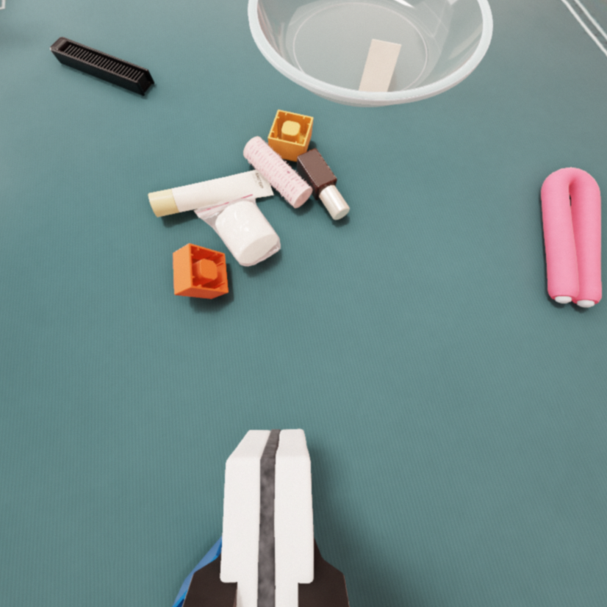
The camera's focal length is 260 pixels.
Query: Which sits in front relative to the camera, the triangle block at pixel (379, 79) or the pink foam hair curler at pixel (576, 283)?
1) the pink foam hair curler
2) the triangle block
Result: 1) the pink foam hair curler
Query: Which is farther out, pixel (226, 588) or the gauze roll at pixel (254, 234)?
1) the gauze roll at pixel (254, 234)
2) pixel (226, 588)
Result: 1) the gauze roll at pixel (254, 234)
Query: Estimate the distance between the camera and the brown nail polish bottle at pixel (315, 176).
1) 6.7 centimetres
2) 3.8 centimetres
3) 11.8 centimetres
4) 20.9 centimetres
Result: 4) 20.9 centimetres
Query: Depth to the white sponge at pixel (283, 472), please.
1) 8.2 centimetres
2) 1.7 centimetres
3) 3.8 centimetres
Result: 1) 8.2 centimetres
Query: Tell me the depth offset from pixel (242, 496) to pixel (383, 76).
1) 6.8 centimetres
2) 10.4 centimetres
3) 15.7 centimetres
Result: 3) 15.7 centimetres
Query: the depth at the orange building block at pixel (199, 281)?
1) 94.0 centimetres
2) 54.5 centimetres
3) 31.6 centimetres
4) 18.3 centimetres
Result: 4) 18.3 centimetres
